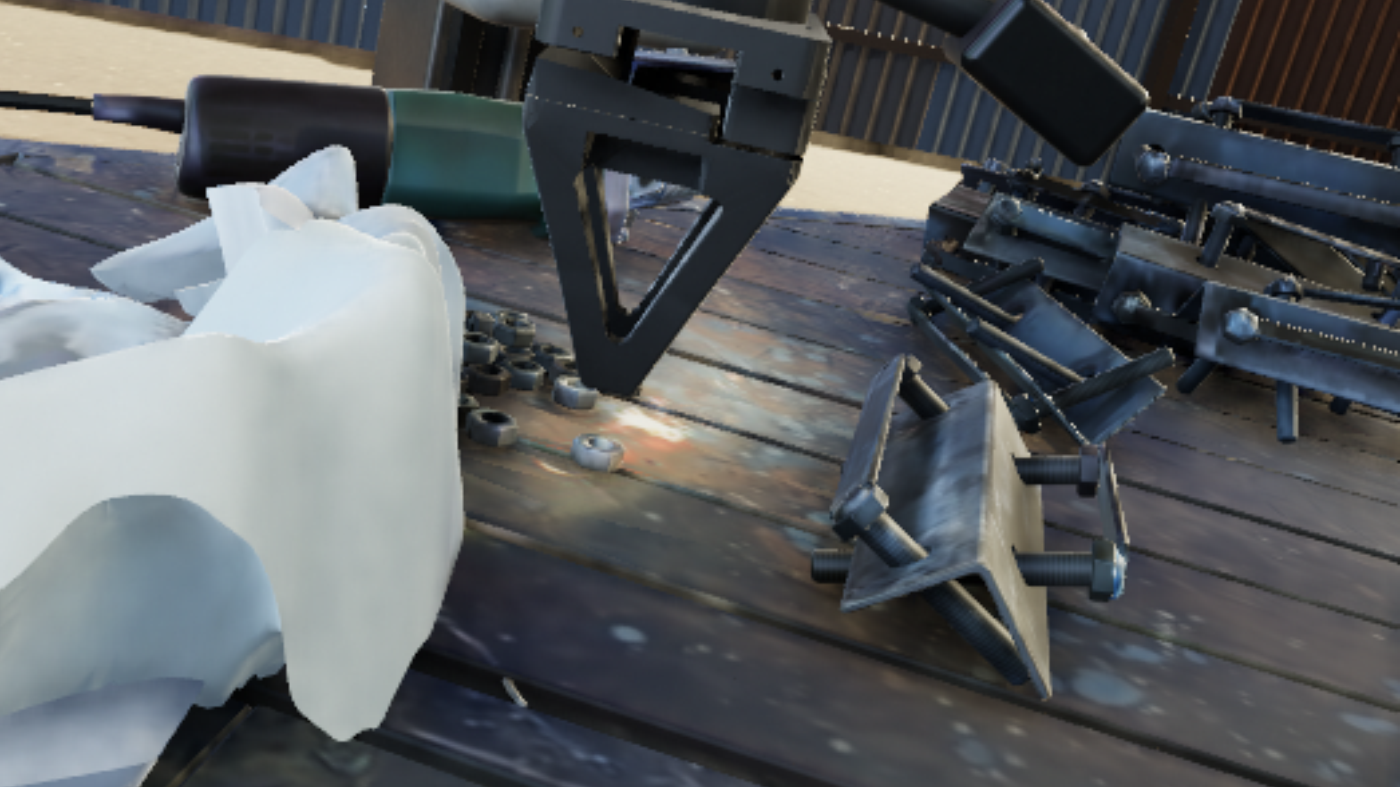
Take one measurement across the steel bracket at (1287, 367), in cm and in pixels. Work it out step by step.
Real size: about 6.9 cm
Edge pixels: (1287, 279), (1287, 444)
Size in pixels = 444 - 279 = 165 px
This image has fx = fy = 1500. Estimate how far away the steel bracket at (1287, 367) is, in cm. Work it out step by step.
Distance = focal length * real size / size in pixels = 1500 * 6.9 / 165 = 62.7 cm
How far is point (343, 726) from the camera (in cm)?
24.2
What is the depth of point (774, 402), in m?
0.50
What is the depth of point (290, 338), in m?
0.25
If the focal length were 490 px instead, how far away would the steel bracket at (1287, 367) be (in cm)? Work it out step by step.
Distance = focal length * real size / size in pixels = 490 * 6.9 / 165 = 20.5 cm
